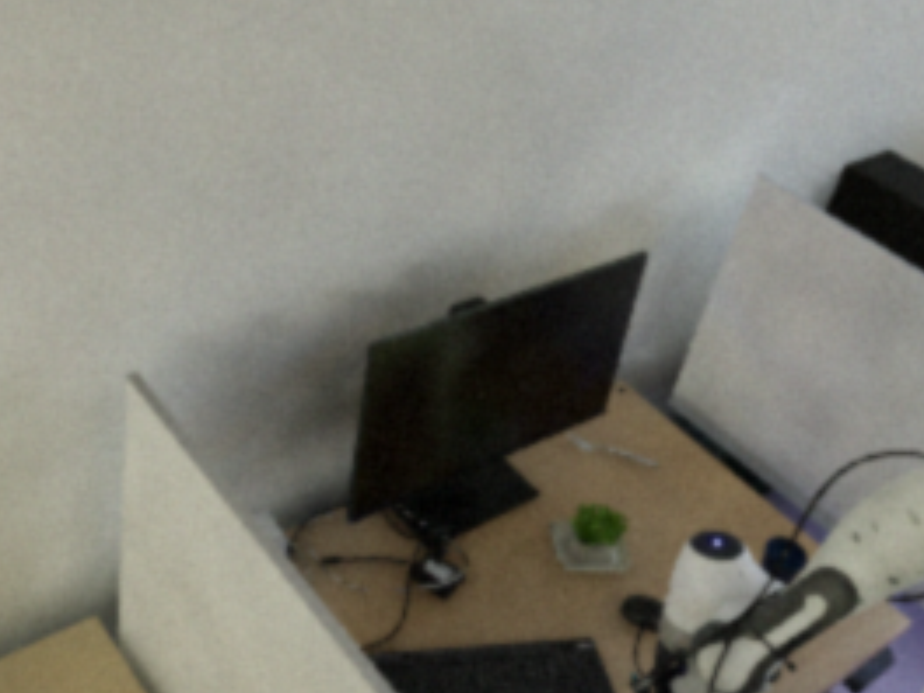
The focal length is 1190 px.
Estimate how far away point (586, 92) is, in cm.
207.3
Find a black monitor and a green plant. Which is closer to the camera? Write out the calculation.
Black monitor: at (425, 393), depth ≈ 192.1 cm
Green plant: at (610, 551), depth ≈ 214.7 cm
Comparison: 192.1 < 214.7
Answer: black monitor
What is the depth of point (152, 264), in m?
1.661
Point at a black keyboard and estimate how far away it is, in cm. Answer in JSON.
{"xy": [470, 673], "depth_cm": 190.1}
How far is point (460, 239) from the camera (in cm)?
208.1
